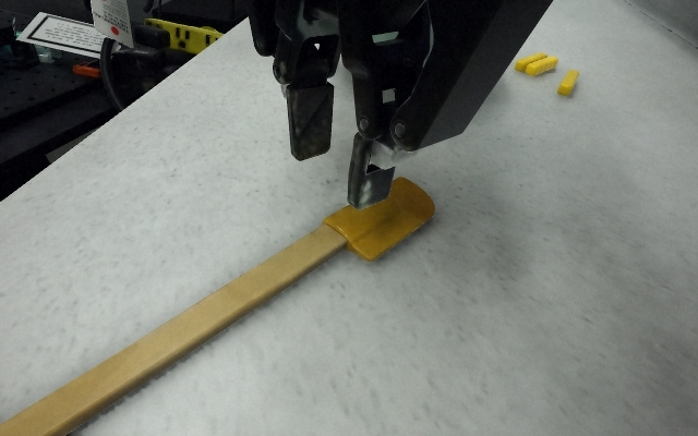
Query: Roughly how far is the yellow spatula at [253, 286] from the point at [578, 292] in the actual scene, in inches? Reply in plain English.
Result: Around 6 inches, point to point.
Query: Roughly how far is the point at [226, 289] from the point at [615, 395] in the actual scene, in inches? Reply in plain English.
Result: Around 7 inches, point to point.
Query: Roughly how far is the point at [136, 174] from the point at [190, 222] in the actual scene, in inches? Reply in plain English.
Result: Around 2 inches, point to point.
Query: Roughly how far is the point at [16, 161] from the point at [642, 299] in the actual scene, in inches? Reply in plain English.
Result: Around 19 inches, point to point.
